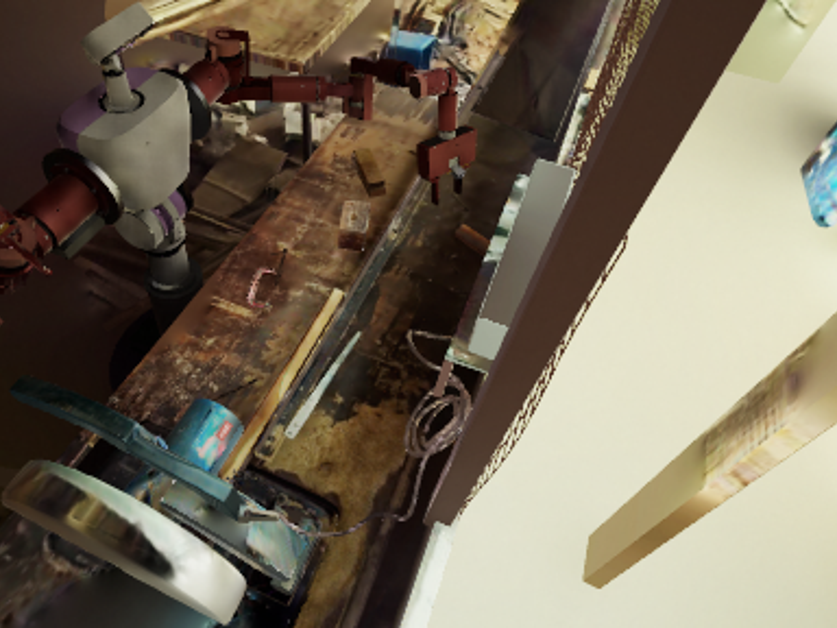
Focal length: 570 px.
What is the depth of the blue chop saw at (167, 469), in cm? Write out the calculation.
Real size ≈ 27.2 cm
Edges: (116, 566), (206, 399)
Size in the image = √((206 - 116)² + (566 - 399)²) = 190 px
Distance from the camera = focal length × real size / size in the image = 570 × 27.2 / 190 = 81.6 cm
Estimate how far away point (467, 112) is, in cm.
191.7
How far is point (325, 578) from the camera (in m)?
0.999
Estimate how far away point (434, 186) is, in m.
1.457
